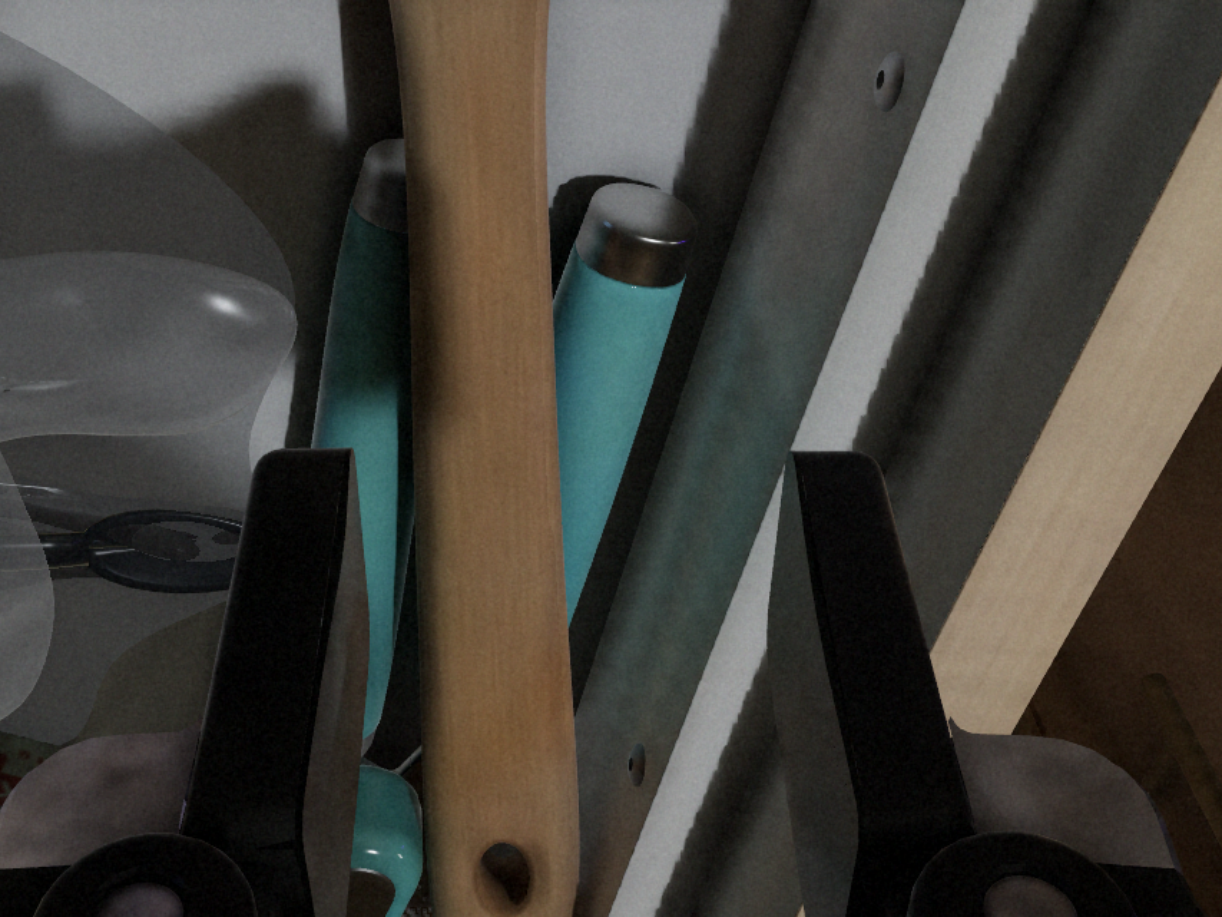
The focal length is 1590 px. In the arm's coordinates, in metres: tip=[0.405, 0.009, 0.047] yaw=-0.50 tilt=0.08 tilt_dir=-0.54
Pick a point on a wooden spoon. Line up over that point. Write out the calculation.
Wooden spoon: pixel (486, 636)
Where the gripper would land: (495, 13)
Offset right in the picture ≈ -0.004 m
Offset up in the picture ≈ -0.106 m
Picture right, in the arm's axes = (cos(yaw), sin(yaw)) = (cos(-0.50), sin(-0.50)) = (0.878, -0.479)
Picture up, in the arm's axes = (-sin(yaw), cos(yaw)) = (0.479, 0.878)
Move = offset right × picture right + offset up × picture up = -0.004 × (0.878, -0.479) + (-0.106) × (0.479, 0.878) = (-0.054, -0.091) m
Target = tip + move = (0.405, 0.009) + (-0.054, -0.091) = (0.351, -0.082) m
Length of the move = √((-0.054)² + (-0.091)²) = 0.106 m
Lined up already (within 0.02 m)? 0.106 ≥ 0.02, so no
